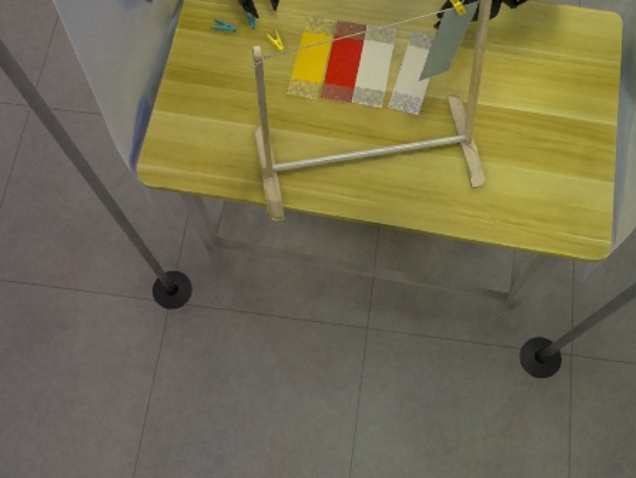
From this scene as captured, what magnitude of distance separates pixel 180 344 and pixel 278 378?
1.019 ft

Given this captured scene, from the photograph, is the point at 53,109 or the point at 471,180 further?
the point at 53,109

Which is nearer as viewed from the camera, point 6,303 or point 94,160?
point 6,303

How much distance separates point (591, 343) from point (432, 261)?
0.516 metres

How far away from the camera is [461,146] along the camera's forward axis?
5.321 feet

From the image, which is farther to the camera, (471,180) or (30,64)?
(30,64)

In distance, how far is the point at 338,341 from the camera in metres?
2.243

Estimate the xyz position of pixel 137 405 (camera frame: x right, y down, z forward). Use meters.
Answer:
(-0.521, 0.481, 2.190)

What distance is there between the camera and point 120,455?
2.145 m

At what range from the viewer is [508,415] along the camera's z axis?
216.5cm

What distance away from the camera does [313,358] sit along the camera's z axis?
7.309 feet

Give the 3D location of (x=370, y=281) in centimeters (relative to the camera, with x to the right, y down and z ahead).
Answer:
(15.8, 13.0, 230.3)

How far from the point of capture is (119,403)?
2194 millimetres

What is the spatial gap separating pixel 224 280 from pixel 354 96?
33.75 inches

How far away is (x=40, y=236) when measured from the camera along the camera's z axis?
236.9 centimetres

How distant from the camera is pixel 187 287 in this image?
2295mm

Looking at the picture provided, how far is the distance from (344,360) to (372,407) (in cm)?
15.7
